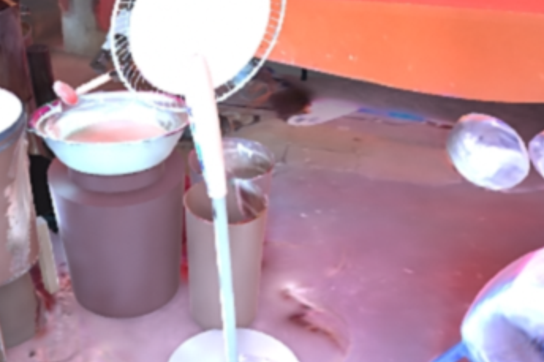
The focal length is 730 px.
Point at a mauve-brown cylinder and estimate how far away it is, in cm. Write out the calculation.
Pixel: (111, 260)
Endpoints: (60, 239), (181, 231)
Size in the image = √((181 - 60)² + (239 - 231)²) = 121 px
True size ≈ 41.5 cm
Depth = focal length · true size / size in the image = 730 · 41.5 / 121 = 250.4 cm
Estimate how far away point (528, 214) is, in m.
3.06
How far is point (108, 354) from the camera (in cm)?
244.3
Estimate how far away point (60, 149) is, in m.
2.22
